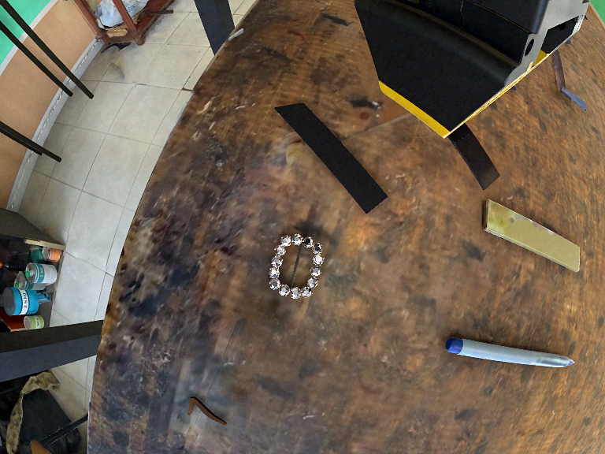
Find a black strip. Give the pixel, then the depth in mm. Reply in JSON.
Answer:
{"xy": [476, 154], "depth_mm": 115}

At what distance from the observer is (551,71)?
0.172m

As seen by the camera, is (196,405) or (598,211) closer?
(196,405)

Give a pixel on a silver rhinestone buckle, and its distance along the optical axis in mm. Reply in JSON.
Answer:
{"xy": [309, 240], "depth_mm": 137}

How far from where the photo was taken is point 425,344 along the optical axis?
13.1cm

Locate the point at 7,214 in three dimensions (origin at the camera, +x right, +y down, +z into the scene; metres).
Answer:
(-1.483, -0.061, 0.827)

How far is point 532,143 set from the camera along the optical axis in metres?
0.155

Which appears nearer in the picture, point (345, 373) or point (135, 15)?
point (345, 373)

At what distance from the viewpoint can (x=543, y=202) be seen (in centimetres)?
14.6

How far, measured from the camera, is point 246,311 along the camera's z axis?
0.443 ft

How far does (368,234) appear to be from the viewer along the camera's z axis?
0.142m

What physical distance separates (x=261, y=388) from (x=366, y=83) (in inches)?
7.51

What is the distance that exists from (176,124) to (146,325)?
12.3cm

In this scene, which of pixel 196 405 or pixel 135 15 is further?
pixel 135 15

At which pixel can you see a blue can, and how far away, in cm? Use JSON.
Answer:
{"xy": [23, 305], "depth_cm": 79.4}

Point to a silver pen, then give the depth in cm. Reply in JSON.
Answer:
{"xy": [468, 349], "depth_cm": 12.1}

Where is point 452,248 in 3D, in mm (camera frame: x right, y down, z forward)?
(84, 12, 141)

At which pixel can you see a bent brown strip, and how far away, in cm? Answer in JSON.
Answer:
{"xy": [190, 411], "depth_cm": 12.2}

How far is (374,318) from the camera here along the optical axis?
13.4cm

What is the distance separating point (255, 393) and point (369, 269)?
0.089 m

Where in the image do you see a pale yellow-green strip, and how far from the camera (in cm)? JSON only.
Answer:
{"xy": [538, 237], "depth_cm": 13.7}

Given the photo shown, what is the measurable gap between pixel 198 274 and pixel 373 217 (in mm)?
97

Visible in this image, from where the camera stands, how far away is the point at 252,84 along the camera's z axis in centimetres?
15.9
